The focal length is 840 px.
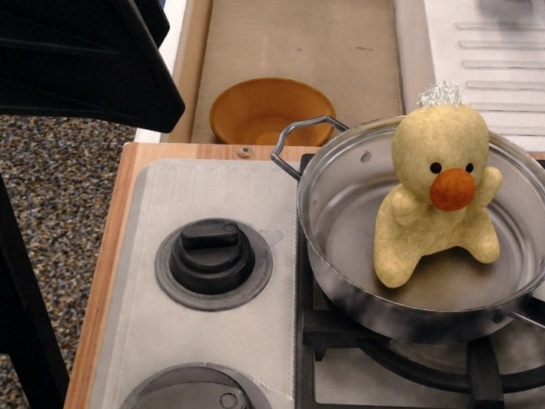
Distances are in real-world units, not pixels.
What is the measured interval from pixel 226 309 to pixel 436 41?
8.90 inches

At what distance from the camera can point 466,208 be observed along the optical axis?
31.3 centimetres

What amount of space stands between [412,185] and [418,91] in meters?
0.244

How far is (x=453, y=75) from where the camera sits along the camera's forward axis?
46.1 centimetres

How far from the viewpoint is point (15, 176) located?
115.7cm

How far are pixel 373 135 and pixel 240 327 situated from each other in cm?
9.3

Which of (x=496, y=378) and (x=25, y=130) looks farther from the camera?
(x=25, y=130)

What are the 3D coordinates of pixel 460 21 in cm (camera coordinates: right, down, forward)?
(11.0, -10.7, 49.4)

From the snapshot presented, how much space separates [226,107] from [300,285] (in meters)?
0.244

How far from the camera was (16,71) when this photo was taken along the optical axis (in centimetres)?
24.5

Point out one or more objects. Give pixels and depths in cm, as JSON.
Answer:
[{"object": "yellow stuffed duck", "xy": [439, 157], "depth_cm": 28.5}, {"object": "stove knob", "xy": [220, 256], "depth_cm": 34.0}]

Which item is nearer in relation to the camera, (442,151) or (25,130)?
(442,151)

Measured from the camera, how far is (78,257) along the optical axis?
3.473 ft

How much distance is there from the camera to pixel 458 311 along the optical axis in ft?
0.903

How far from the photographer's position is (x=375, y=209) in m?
0.348

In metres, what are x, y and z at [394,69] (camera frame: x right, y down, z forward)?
(0.090, -0.100, 0.622)

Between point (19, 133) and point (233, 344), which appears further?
point (19, 133)

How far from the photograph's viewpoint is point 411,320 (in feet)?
0.944
